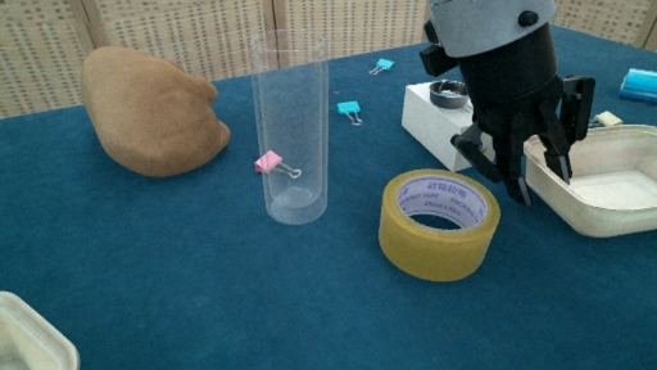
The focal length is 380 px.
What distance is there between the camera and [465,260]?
312 millimetres

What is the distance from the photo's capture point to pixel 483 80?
321mm

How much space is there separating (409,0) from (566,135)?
85.6 cm

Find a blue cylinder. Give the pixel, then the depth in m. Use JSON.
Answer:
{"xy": [644, 88], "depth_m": 0.589}

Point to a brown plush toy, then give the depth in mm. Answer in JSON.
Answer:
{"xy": [181, 136], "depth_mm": 424}

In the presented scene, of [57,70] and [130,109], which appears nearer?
[130,109]

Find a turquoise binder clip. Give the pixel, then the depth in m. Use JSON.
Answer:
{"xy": [347, 108], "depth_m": 0.579}

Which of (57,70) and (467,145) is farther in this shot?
(57,70)

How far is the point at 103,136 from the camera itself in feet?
1.354

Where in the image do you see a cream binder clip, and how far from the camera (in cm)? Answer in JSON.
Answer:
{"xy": [607, 118], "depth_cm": 54.0}

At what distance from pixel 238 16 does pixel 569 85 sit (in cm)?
96.6

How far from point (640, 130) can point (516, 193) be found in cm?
18.8

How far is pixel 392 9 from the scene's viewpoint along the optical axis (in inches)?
43.17

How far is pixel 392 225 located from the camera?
32.2cm

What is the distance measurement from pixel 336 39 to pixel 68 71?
74.1 cm

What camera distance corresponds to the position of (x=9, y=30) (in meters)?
0.891

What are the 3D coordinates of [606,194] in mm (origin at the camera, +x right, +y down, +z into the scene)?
(302, 10, 414)

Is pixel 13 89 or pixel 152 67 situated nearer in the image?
pixel 152 67

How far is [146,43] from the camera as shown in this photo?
1.059 metres

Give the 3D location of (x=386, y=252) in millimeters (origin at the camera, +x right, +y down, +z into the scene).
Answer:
(53, 61, 346)

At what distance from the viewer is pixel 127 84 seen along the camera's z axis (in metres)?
0.406

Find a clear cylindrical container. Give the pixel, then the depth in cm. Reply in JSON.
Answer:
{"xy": [295, 112], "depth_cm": 30.9}
